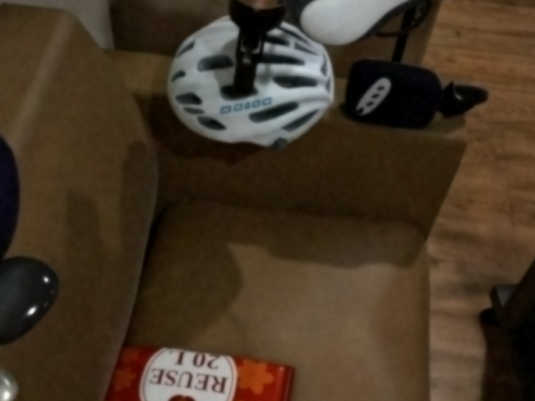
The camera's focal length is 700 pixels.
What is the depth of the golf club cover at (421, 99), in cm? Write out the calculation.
True span: about 20.9 cm
Edge pixels: (345, 87), (472, 108)
Span in pixels = sqrt((472 - 345)^2 + (108 - 87)^2) = 129 px
Distance from the camera = focal length * true span / span in pixels = 700 * 20.9 / 129 = 113.4 cm
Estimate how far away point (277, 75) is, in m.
0.962
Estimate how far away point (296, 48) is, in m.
0.991
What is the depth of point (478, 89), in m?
1.157
